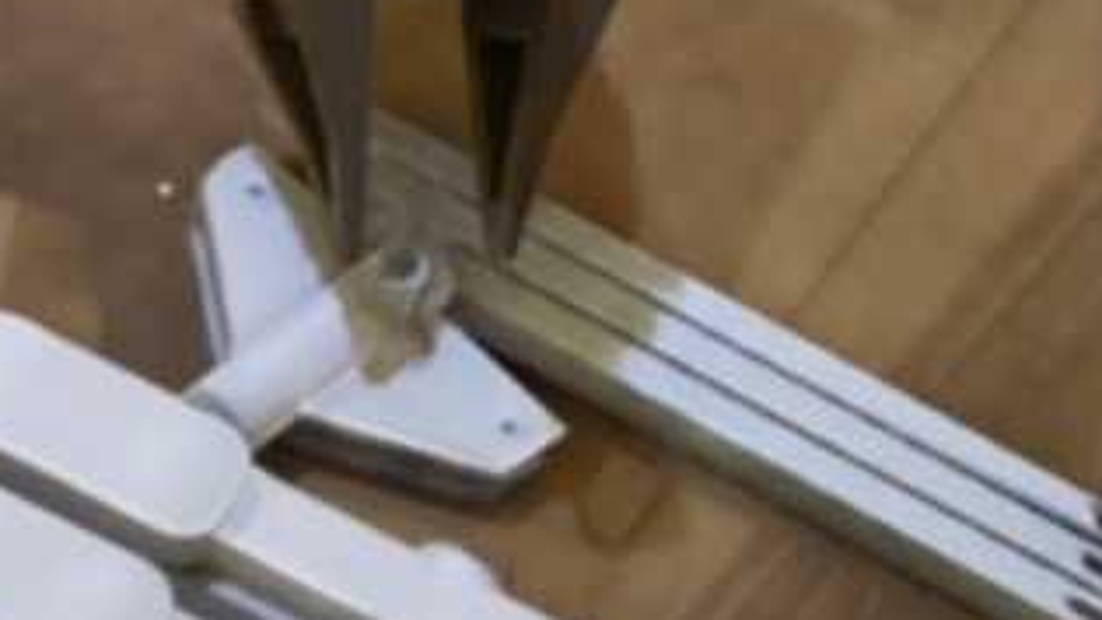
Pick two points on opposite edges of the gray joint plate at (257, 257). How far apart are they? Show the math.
True size: about 11.3 cm
Opposite edges: (192, 262), (542, 462)
Apparent size = sqrt((542 - 192)^2 + (462 - 262)^2) = 403 px
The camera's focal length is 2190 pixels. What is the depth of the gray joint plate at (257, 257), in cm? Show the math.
Distance = focal length * true size / apparent size = 2190 * 11.3 / 403 = 61.4 cm
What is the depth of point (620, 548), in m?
0.610
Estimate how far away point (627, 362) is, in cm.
62.4
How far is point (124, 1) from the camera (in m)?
0.660
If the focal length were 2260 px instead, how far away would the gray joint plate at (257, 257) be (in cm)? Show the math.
Distance = focal length * true size / apparent size = 2260 * 11.3 / 403 = 63.4 cm
